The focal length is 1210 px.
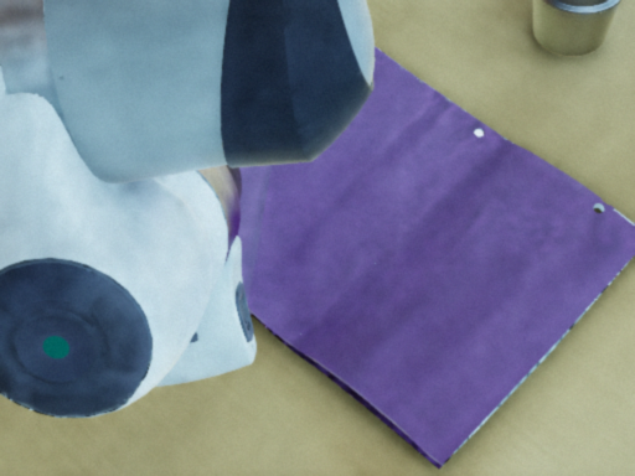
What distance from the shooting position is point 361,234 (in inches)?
34.18

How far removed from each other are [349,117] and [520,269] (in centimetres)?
40.6

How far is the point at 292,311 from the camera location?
839mm

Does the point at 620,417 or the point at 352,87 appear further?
the point at 620,417

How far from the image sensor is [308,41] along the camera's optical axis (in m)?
0.429

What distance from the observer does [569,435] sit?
794 mm

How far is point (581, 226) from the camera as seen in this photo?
86.3 centimetres

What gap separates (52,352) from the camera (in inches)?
17.29

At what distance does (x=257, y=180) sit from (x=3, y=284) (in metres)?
0.459

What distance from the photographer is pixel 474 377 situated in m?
0.804

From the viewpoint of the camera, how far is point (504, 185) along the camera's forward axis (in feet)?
2.894

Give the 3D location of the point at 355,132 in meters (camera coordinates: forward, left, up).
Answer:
(0.911, -0.029, 0.080)

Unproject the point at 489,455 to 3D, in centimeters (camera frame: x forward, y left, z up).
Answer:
(78.9, -11.2, -14.2)

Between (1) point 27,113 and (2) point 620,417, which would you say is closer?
(1) point 27,113

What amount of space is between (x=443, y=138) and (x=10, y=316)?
0.529 metres

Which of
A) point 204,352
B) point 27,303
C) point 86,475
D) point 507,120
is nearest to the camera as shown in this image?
point 27,303

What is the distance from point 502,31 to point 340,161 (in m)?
0.186

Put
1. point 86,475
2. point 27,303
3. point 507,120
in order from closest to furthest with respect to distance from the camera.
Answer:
point 27,303, point 86,475, point 507,120

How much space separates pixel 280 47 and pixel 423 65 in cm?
54.4

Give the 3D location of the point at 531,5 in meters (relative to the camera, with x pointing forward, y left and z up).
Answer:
(0.983, -0.174, 0.190)

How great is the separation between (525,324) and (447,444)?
10.3 centimetres

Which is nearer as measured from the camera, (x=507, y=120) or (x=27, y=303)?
(x=27, y=303)

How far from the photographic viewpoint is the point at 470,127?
915 mm
